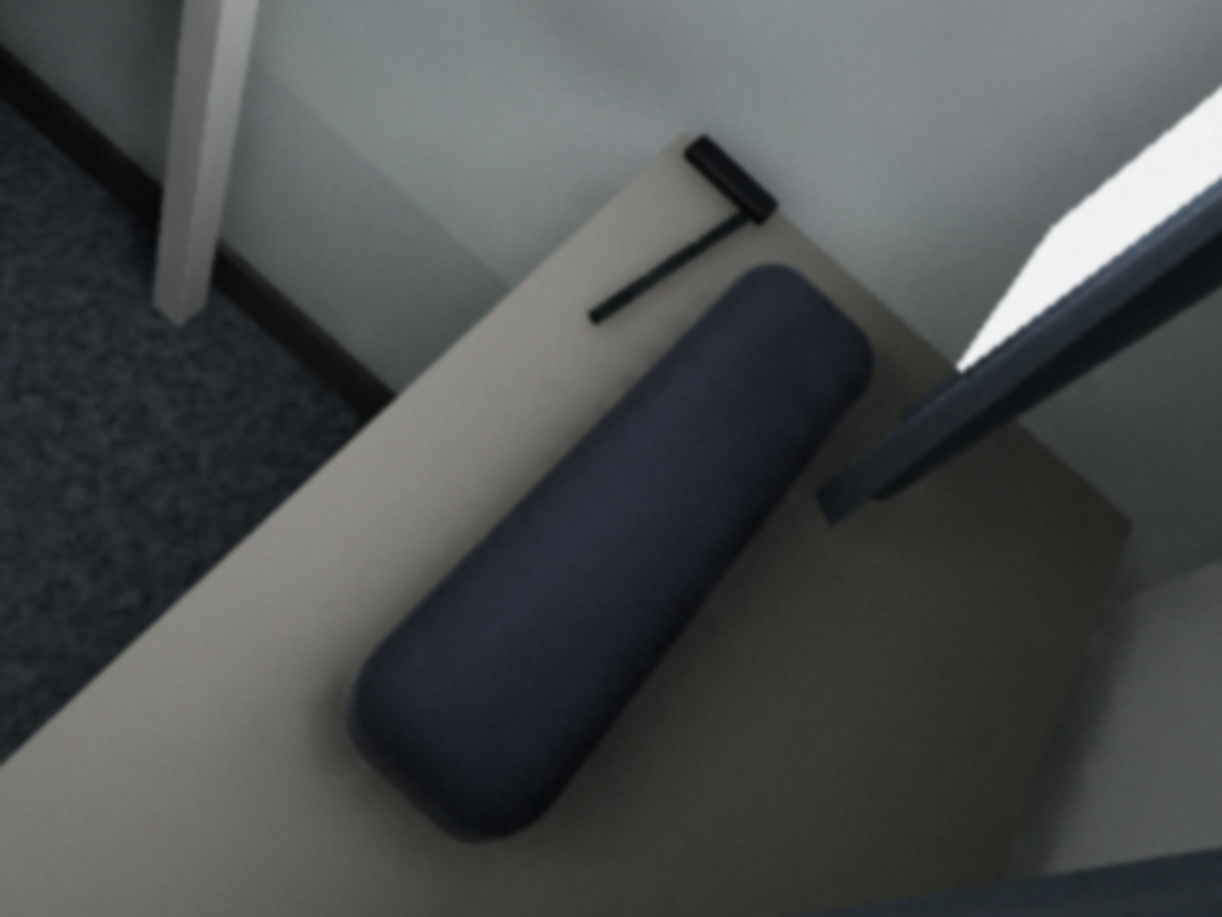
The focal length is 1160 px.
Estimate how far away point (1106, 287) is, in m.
0.483
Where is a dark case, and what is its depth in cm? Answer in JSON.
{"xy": [558, 613], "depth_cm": 52.3}
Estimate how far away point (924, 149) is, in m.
0.742
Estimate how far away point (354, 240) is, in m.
1.162
